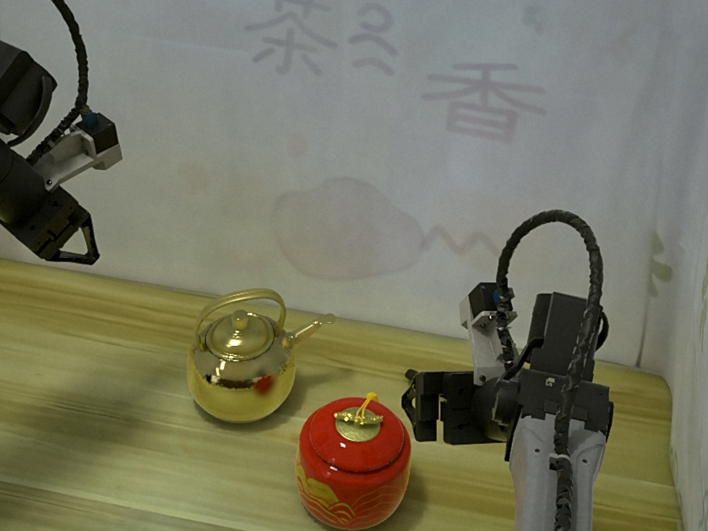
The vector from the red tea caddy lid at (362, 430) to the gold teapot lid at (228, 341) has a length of 0.2 meters.
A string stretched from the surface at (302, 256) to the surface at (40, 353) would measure 0.4 meters.
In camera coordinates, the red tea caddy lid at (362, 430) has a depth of 1.1 meters.
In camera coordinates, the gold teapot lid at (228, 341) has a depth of 1.2 meters.
